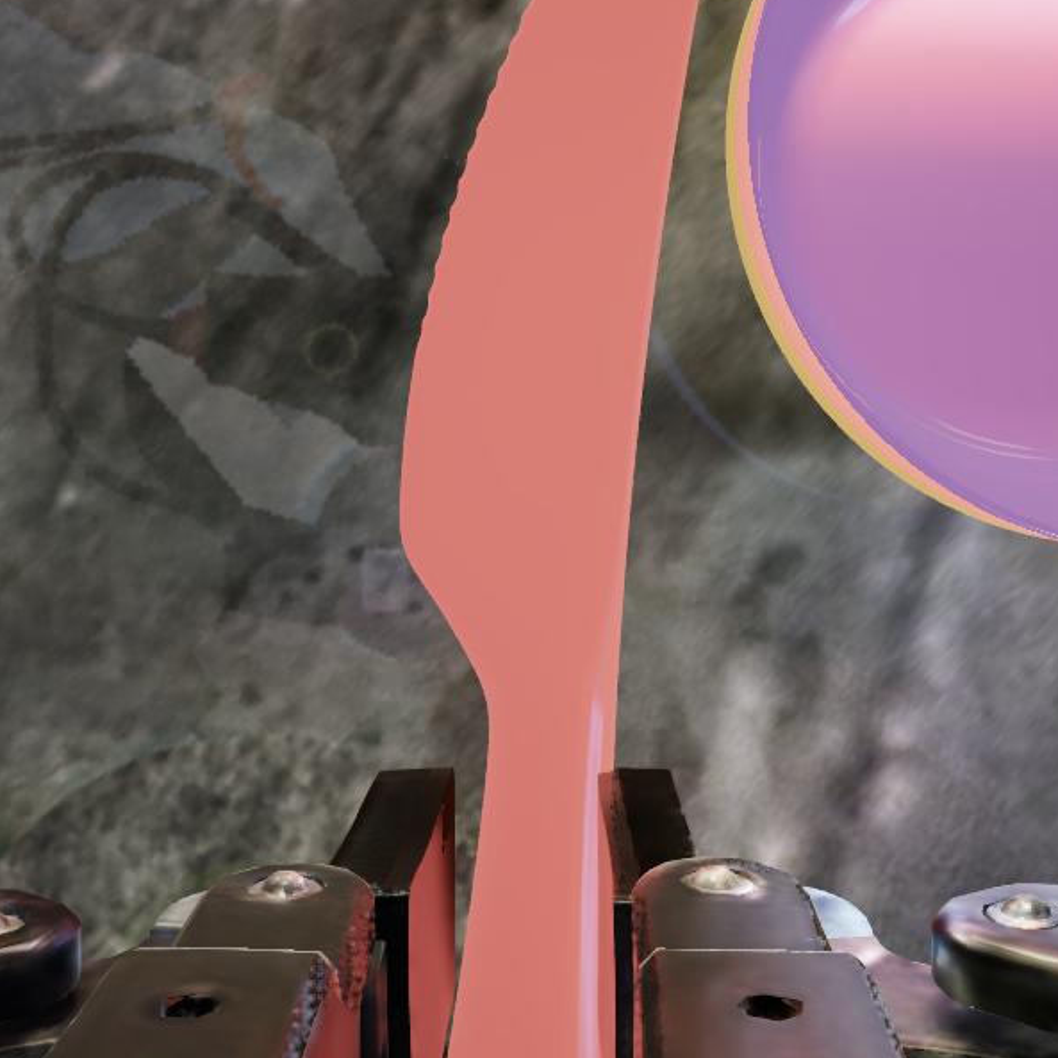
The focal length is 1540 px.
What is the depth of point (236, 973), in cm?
7.6
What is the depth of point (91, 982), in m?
0.100
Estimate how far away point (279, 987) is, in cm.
7.4
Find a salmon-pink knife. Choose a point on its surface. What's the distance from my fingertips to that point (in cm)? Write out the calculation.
Where the fingertips would meet: at (523, 882), depth ≈ 14.6 cm
Salmon-pink knife: at (543, 580), depth ≈ 14.2 cm
Forward = object depth - fingertip depth = 14.2 - 14.6 = -0.4 cm
Right of the fingertips ≈ 0.2 cm
Down from the fingertips ≈ -2.9 cm
Straight-line distance = √(forward² + right² + down²) = √((-0.4)² + 0.2² + (-2.9)²) = 2.9 cm
